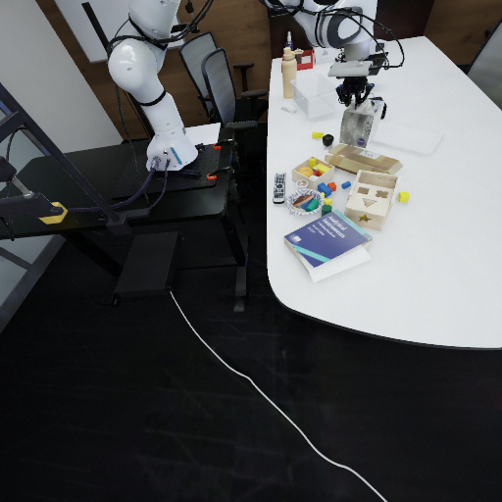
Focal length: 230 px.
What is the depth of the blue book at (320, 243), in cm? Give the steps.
True span ~ 24.2 cm
Endpoints: (296, 256), (357, 226)
Apparent span = sqrt((357 - 296)**2 + (256 - 226)**2) = 68 px
Distance from the camera = focal length * true span / apparent span = 230 * 24.2 / 68 = 81.9 cm
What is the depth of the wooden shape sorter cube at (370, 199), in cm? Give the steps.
True span ~ 19.7 cm
Endpoints: (363, 227), (378, 172)
Apparent span = sqrt((378 - 363)**2 + (227 - 172)**2) = 57 px
Distance from the camera = focal length * true span / apparent span = 230 * 19.7 / 57 = 79.5 cm
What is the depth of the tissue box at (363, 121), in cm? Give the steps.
True span ~ 14.7 cm
Endpoints: (342, 117), (378, 125)
Apparent span = sqrt((378 - 342)**2 + (125 - 117)**2) = 37 px
Distance from the camera = focal length * true span / apparent span = 230 * 14.7 / 37 = 91.4 cm
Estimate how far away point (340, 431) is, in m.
1.109
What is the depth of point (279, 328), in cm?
143.7
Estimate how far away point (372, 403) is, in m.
1.152
